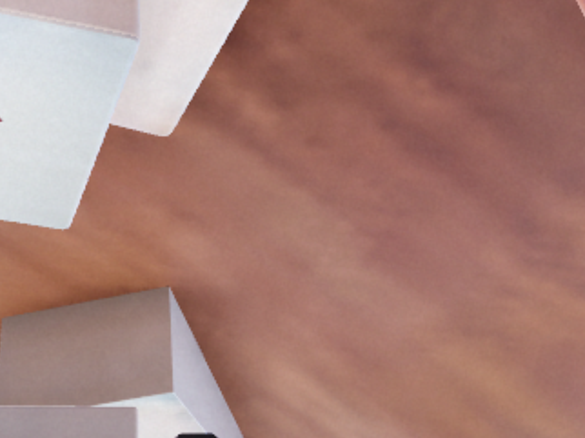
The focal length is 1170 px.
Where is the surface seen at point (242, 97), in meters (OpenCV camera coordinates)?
(-0.007, -0.017, 0.159)

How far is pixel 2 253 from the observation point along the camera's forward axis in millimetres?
181

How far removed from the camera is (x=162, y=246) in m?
0.183

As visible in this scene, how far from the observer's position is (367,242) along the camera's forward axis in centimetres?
18.7

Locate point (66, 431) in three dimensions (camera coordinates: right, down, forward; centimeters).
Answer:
(-2.1, 2.0, 10.8)

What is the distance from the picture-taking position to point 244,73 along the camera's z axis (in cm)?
15.6

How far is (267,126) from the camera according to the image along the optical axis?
164 millimetres

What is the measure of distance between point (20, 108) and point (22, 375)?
82mm

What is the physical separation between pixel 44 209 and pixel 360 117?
54 millimetres

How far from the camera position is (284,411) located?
22.6 centimetres

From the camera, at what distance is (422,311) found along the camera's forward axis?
0.204 meters

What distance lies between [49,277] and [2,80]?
0.079 m

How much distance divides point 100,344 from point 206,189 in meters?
0.033

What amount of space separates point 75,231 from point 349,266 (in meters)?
0.045

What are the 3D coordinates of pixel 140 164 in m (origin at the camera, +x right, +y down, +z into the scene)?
(-0.022, -0.008, 0.168)

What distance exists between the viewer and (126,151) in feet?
0.542

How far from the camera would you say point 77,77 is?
0.112m
